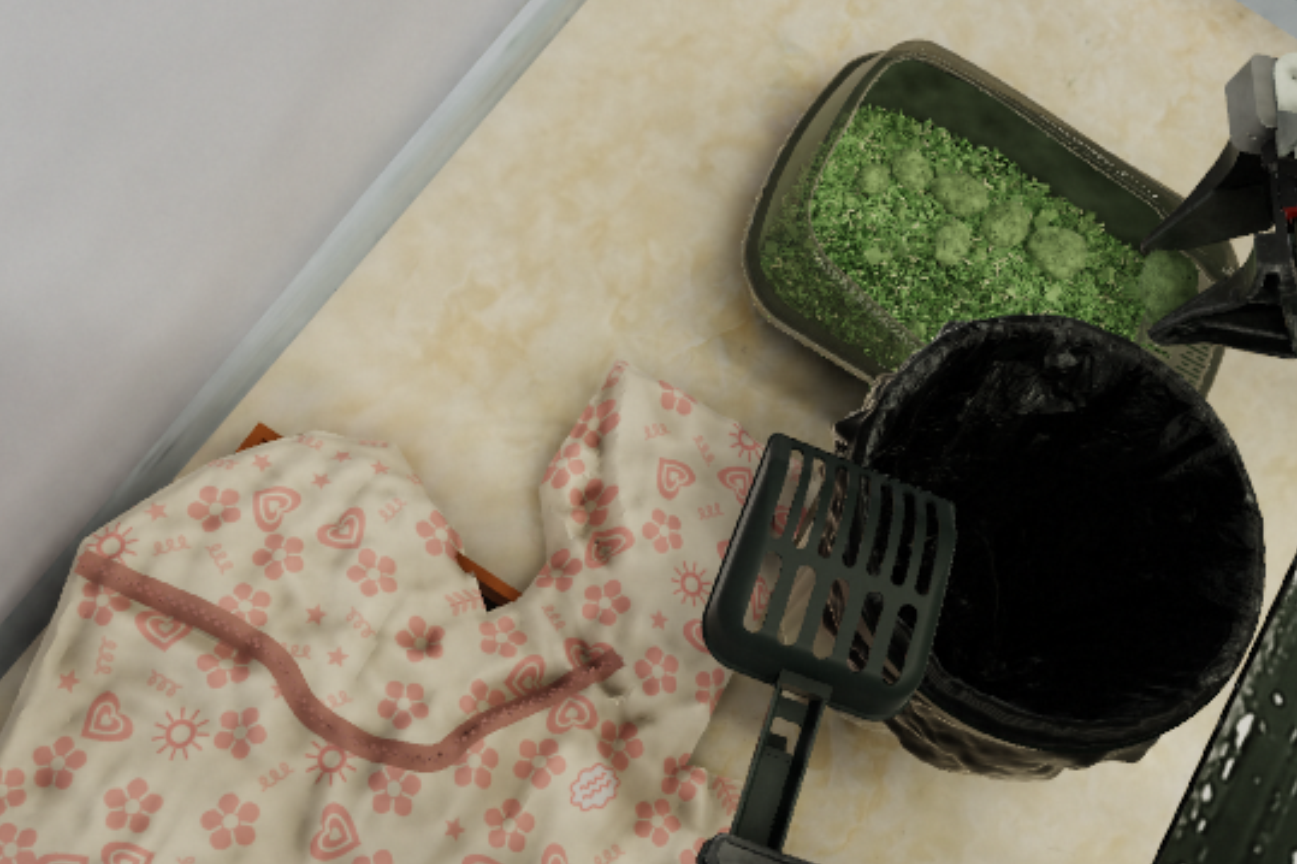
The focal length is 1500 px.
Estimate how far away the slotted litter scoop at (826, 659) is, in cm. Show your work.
Actual size: about 9.7 cm
Opposite edges: (703, 613), (914, 693)
Size in the image = sqrt((914 - 703)^2 + (693 - 613)^2) = 226 px
Distance = focal length * actual size / size in the image = 1500 * 9.7 / 226 = 64.4 cm
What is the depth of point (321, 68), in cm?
89.8
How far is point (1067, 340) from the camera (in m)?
0.86
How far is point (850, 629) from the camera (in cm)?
63.9
